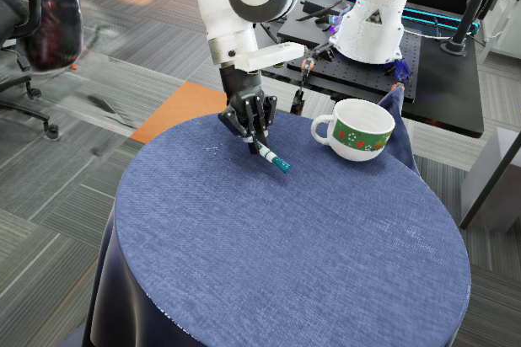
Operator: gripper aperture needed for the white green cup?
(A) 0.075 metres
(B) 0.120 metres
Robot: (B) 0.120 metres
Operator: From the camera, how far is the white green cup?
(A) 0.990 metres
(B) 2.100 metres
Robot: (A) 0.990 metres
